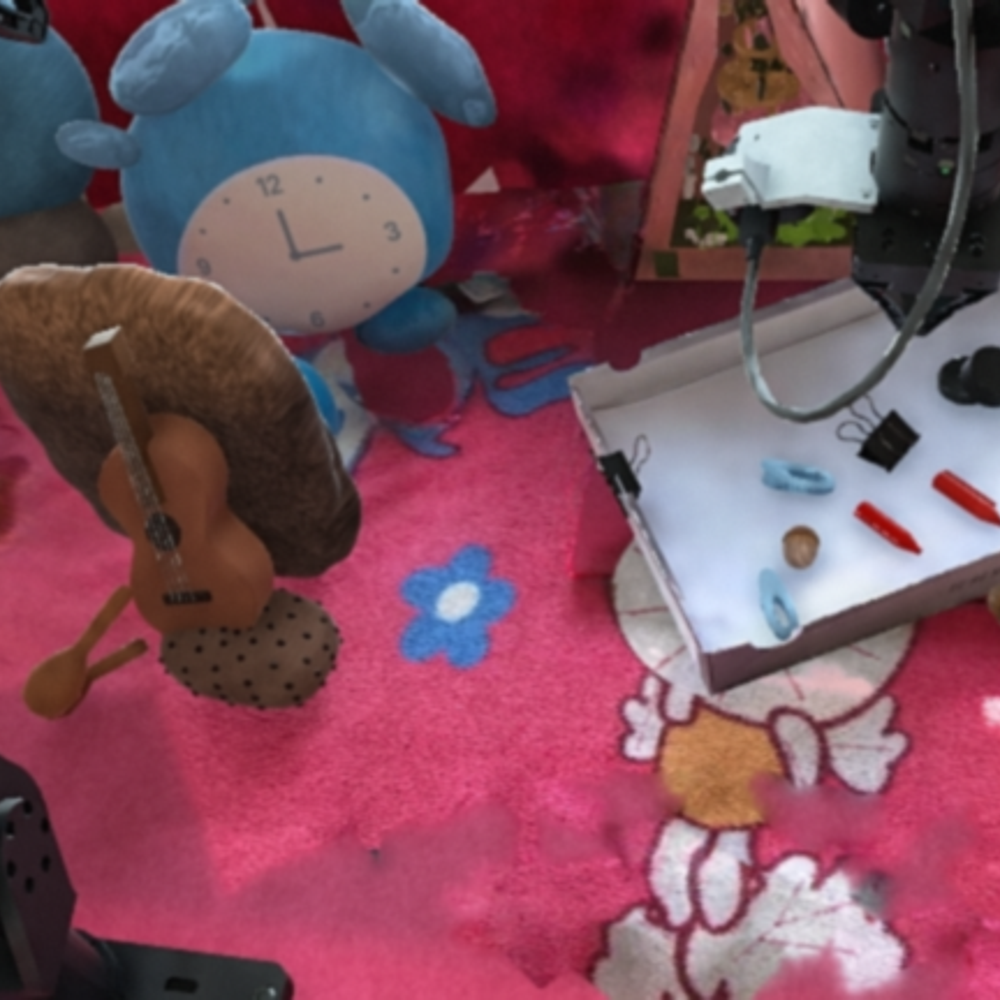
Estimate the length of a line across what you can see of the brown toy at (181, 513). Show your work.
Actual size ≈ 20.8 cm
Edge pixels: (153, 270), (202, 696)
Size in the image = √((202 - 153)² + (696 - 270)²) = 429 px
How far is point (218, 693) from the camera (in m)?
0.641
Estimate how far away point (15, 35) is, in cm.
48.7
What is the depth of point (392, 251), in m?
0.756
